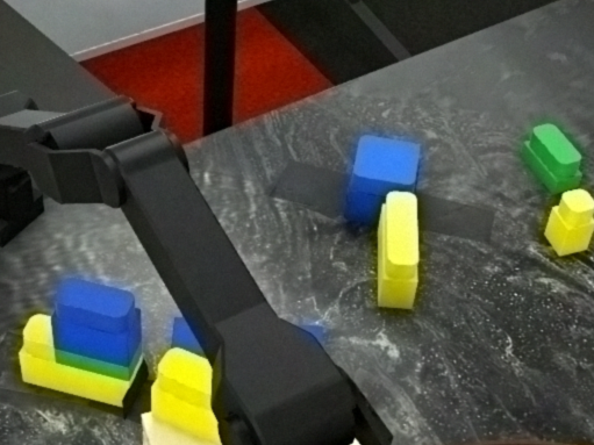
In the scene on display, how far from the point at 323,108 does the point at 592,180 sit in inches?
11.45

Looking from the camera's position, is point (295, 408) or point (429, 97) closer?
point (295, 408)

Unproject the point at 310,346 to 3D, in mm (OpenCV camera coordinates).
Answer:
(8, 71, 701)

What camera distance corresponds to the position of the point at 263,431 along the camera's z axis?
2.185 ft

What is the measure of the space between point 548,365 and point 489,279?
0.107 m

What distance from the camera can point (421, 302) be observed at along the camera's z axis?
3.707 feet

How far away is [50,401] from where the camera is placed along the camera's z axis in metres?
1.027

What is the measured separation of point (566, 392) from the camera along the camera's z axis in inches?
42.14

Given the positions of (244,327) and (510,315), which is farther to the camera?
(510,315)

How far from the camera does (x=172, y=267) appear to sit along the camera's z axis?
72.4 centimetres

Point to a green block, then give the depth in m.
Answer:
(546, 151), 1.234 m

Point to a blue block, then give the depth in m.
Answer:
[380, 163], 1.170 m

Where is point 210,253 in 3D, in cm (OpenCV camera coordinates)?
(-5.1, 1.9, 72.7)

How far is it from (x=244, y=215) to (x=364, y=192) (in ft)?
0.390

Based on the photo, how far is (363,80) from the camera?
1.345 m

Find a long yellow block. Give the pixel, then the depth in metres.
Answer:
[400,284], 1.099 metres

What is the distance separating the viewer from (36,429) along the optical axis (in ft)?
3.306

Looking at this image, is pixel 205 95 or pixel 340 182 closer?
pixel 340 182

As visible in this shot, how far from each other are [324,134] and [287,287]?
0.216 meters

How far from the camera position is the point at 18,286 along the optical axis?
3.642 feet

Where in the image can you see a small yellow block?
(566,235)
